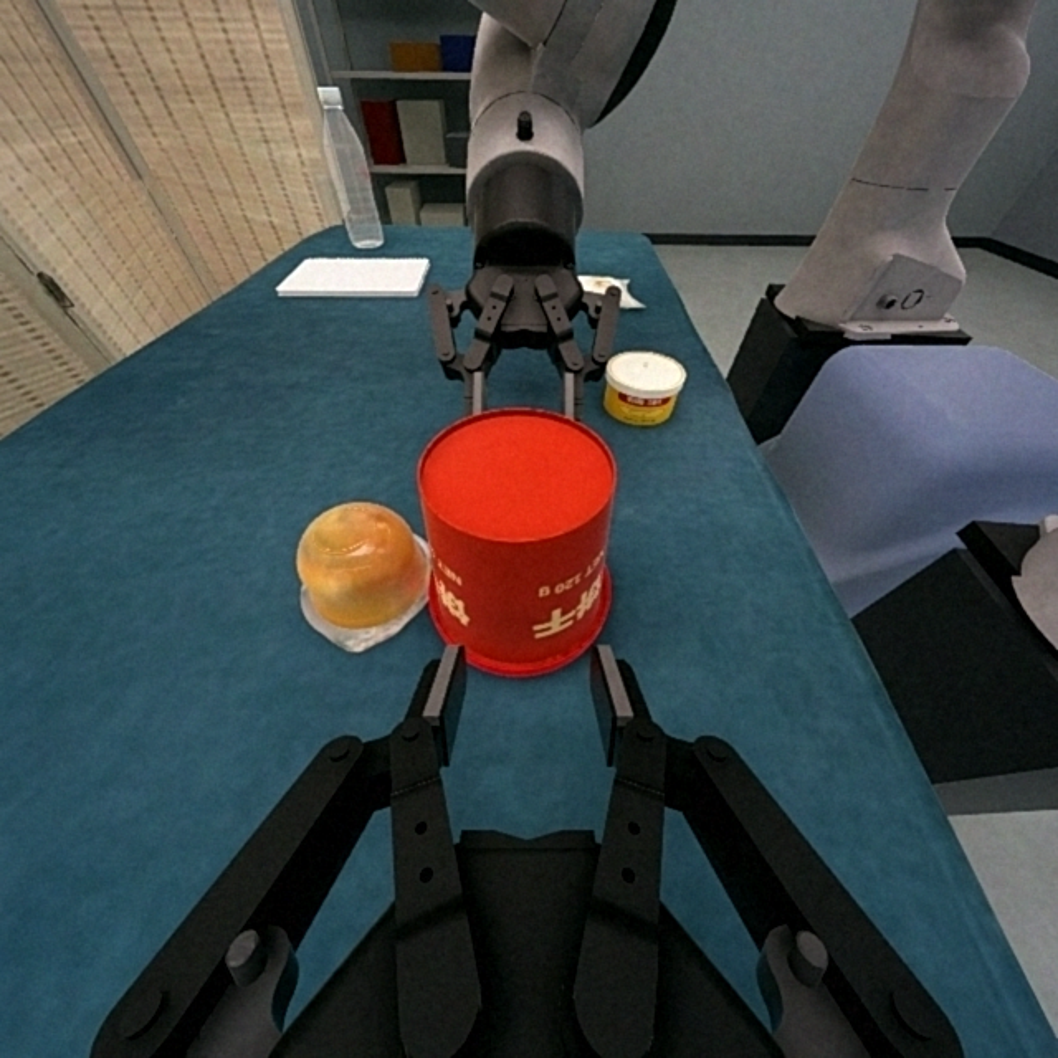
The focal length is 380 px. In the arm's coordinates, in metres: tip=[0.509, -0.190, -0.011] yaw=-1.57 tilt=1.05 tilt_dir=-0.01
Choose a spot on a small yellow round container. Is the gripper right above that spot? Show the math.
Small yellow round container: at (629, 414)
Going straight down, the gripper lands at: (527, 715)
Gap right in the image ≈ 0.101 m
Gap up in the image ≈ 0.272 m
Image right, in the arm's axes = (cos(yaw), sin(yaw)) = (cos(-1.57), sin(-1.57)) = (0.001, -1.000)
Image up, in the arm's axes = (-sin(yaw), cos(yaw)) = (1.000, 0.001)
Move = gap right × image right + gap up × image up = 0.101 × (0.001, -1.000) + 0.272 × (1.000, 0.001) = (0.272, -0.101) m
Target = tip + move = (0.509, -0.190) + (0.272, -0.101) = (0.781, -0.291) m
Length of the move = √(0.272² + (-0.101)²) = 0.290 m
Lined up (within 0.02 m)? 0.290 ≥ 0.02, so no
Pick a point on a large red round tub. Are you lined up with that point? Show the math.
Large red round tub: at (511, 518)
Going straight down, the gripper lands at: (527, 715)
Gap right in the image ≈ -0.007 m
Gap up in the image ≈ 0.051 m
Image right, in the arm's axes = (cos(yaw), sin(yaw)) = (cos(-1.57), sin(-1.57)) = (0.001, -1.000)
Image up, in the arm's axes = (-sin(yaw), cos(yaw)) = (1.000, 0.001)
Move = gap right × image right + gap up × image up = -0.007 × (0.001, -1.000) + 0.051 × (1.000, 0.001) = (0.051, 0.007) m
Target = tip + move = (0.509, -0.190) + (0.051, 0.007) = (0.560, -0.183) m
Length of the move = √(0.051² + 0.007²) = 0.051 m
Lined up (within 0.02 m)? 0.051 ≥ 0.02, so no
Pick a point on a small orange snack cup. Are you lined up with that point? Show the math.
Small orange snack cup: at (339, 549)
Going straight down, the gripper lands at: (527, 715)
Gap right in the image ≈ -0.106 m
Gap up in the image ≈ 0.074 m
Image right, in the arm's axes = (cos(yaw), sin(yaw)) = (cos(-1.57), sin(-1.57)) = (0.001, -1.000)
Image up, in the arm's axes = (-sin(yaw), cos(yaw)) = (1.000, 0.001)
Move = gap right × image right + gap up × image up = -0.106 × (0.001, -1.000) + 0.074 × (1.000, 0.001) = (0.074, 0.106) m
Target = tip + move = (0.509, -0.190) + (0.074, 0.106) = (0.583, -0.084) m
Length of the move = √(0.074² + 0.106²) = 0.129 m
Lined up (within 0.02 m)? 0.129 ≥ 0.02, so no
